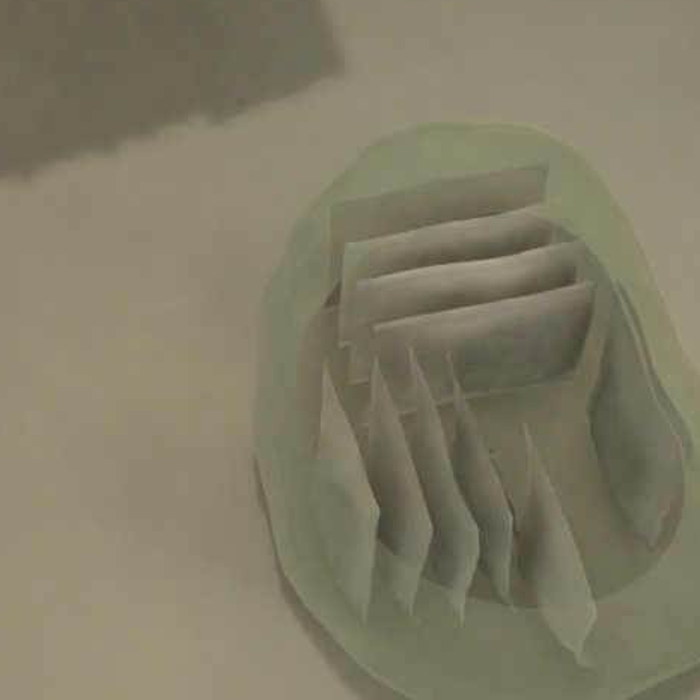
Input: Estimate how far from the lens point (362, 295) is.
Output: about 0.535 m
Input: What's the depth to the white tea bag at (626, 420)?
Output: about 0.524 m
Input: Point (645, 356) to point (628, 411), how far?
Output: about 0.018 m
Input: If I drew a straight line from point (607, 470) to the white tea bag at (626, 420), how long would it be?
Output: about 0.021 m
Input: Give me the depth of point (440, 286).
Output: about 0.539 m
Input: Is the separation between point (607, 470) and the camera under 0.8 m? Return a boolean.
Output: true
